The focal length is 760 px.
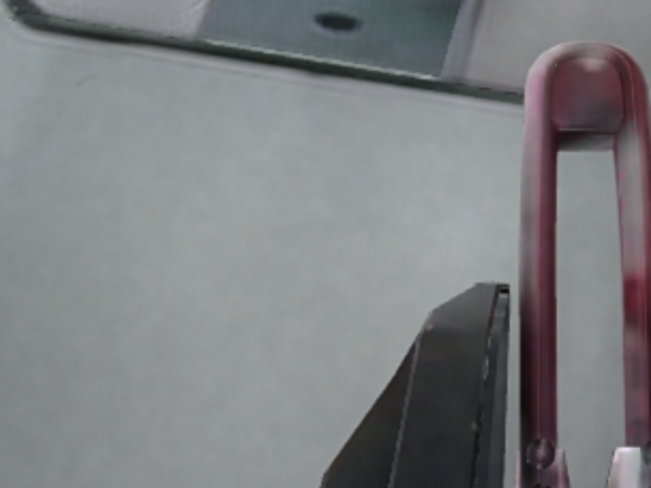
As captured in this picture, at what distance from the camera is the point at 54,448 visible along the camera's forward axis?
0.167 metres

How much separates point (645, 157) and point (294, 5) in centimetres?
11.3

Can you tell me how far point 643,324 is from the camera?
0.093 m

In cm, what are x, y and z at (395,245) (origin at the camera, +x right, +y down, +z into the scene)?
(1.5, 0.0, 16.4)

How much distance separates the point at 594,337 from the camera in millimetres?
144

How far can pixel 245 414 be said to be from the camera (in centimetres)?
15.9

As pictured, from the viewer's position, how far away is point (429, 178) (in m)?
0.168

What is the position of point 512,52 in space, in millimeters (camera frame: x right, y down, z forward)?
(43, -44, 174)

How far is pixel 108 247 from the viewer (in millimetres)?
182

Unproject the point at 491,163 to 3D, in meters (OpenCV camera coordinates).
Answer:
(0.037, -0.018, 0.166)

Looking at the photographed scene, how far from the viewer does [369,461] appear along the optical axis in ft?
0.238

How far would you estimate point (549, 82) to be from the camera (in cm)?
11.1

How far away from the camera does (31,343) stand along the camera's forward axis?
178mm
